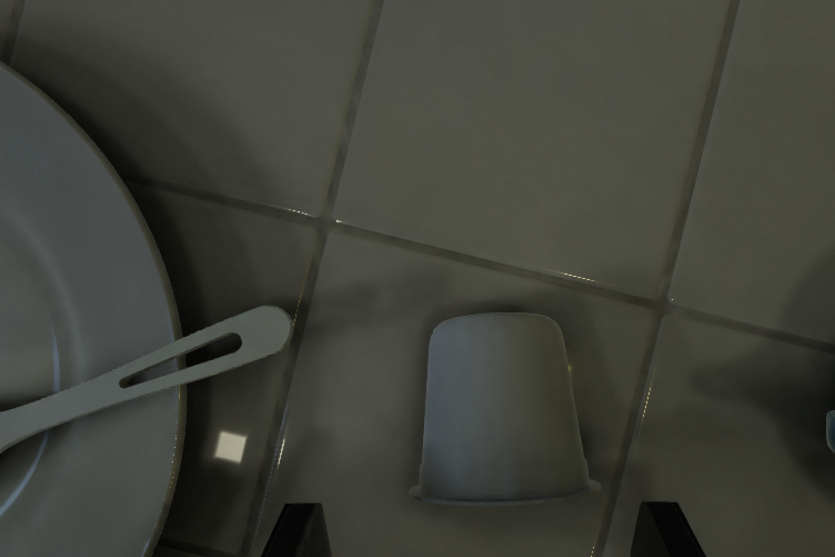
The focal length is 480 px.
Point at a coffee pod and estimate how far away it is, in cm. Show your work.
Position in the image: (512, 360)
Edge pixels: (504, 312), (504, 505)
Size in the image = 505 − 312 = 193 px
Actual size ≈ 4.5 cm
Depth = focal length × actual size / size in the image = 480 × 4.5 / 193 = 11.2 cm
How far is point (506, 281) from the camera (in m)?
0.153
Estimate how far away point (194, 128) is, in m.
0.152
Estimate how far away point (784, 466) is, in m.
0.154
